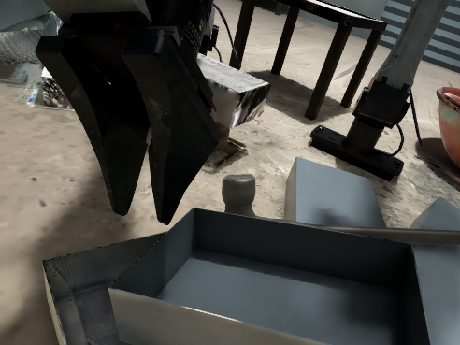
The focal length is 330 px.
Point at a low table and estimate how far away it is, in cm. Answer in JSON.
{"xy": [344, 25], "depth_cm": 73.5}
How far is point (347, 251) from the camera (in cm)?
29.9
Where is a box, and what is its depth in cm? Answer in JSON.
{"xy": [286, 309], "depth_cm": 27.6}
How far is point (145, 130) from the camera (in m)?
0.278
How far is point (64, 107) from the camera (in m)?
0.579
